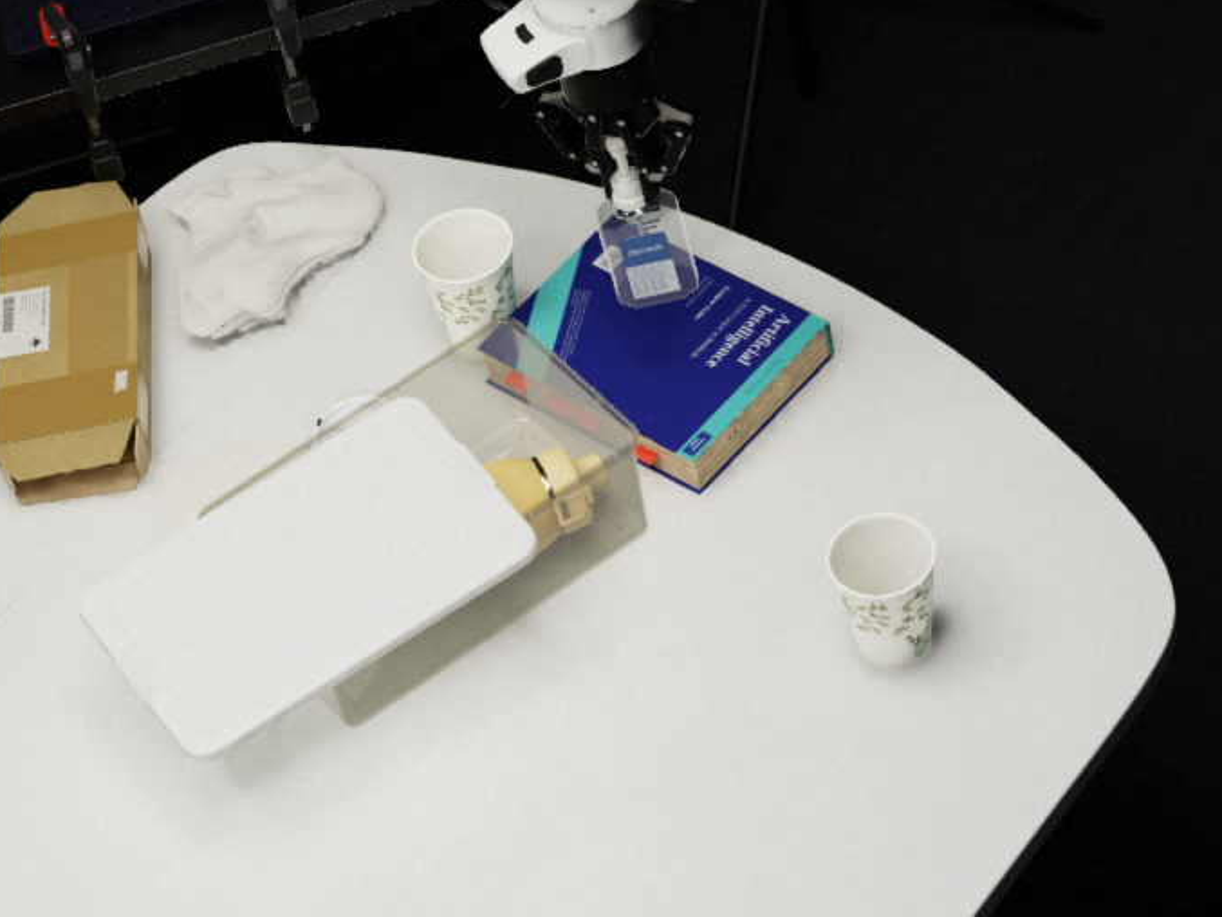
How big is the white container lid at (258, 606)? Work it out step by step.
Real size: about 33.4 cm
Opposite edges: (130, 687), (482, 465)
Size in the image = sqrt((482 - 130)^2 + (687 - 465)^2) = 416 px
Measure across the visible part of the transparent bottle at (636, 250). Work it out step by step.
Real size: about 6.9 cm
Opposite edges: (606, 259), (687, 236)
Size in the image = sqrt((687 - 606)^2 + (259 - 236)^2) = 84 px
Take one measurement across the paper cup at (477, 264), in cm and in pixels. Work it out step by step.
Real size: about 8.1 cm
Opposite edges: (427, 288), (512, 249)
Size in the image = sqrt((512 - 427)^2 + (288 - 249)^2) = 94 px
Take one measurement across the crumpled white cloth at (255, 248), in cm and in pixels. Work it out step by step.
Real size: about 16.2 cm
Opposite edges: (182, 258), (366, 235)
Size in the image = sqrt((366 - 182)^2 + (258 - 235)^2) = 185 px
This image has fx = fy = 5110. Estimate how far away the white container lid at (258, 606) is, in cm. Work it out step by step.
Depth = focal length * real size / size in the image = 5110 * 33.4 / 416 = 410.3 cm
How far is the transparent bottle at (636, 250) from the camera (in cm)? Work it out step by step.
Depth = focal length * real size / size in the image = 5110 * 6.9 / 84 = 419.8 cm
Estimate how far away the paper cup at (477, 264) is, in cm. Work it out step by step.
Depth = focal length * real size / size in the image = 5110 * 8.1 / 94 = 440.3 cm
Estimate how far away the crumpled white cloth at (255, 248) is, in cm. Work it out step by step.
Depth = focal length * real size / size in the image = 5110 * 16.2 / 185 = 447.5 cm
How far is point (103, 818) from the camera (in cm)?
408.9
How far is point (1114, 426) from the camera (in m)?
5.188
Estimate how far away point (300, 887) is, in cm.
401.9
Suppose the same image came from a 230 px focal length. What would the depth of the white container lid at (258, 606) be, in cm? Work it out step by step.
Depth = focal length * real size / size in the image = 230 * 33.4 / 416 = 18.5 cm
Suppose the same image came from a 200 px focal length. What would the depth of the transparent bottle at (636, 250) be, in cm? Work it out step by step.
Depth = focal length * real size / size in the image = 200 * 6.9 / 84 = 16.4 cm
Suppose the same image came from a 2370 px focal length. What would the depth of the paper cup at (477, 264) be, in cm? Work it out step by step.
Depth = focal length * real size / size in the image = 2370 * 8.1 / 94 = 204.2 cm
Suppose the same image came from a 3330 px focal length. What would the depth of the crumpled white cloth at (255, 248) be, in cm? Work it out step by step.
Depth = focal length * real size / size in the image = 3330 * 16.2 / 185 = 291.6 cm
